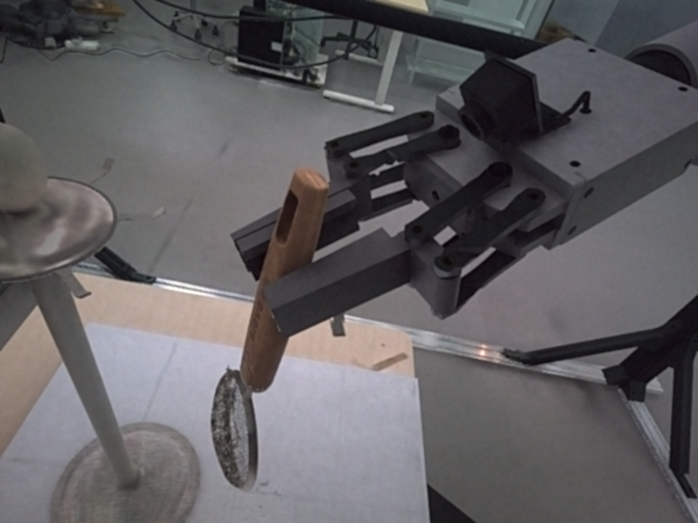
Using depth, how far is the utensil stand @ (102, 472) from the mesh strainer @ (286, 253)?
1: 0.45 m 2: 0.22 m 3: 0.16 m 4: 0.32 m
1
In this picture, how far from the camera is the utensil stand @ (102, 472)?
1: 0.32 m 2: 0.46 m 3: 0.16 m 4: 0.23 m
2
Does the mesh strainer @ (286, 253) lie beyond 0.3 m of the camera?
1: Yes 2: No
2
